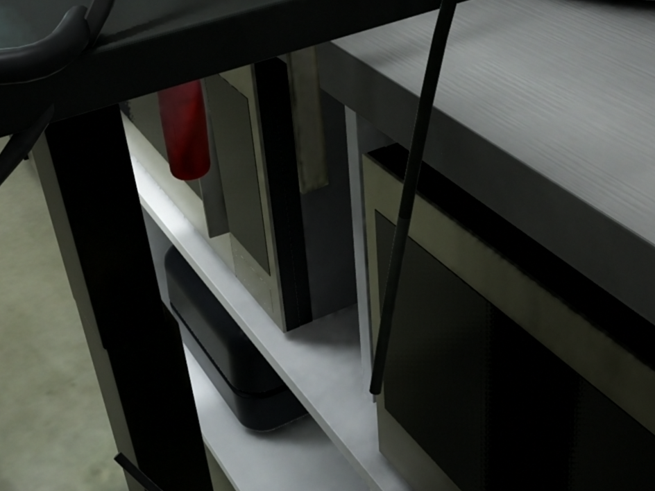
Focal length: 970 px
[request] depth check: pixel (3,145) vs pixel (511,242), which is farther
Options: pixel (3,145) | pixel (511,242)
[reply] pixel (3,145)
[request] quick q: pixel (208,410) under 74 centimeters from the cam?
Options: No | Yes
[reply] No
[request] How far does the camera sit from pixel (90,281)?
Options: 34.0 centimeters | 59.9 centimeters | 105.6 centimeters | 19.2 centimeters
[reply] 59.9 centimeters
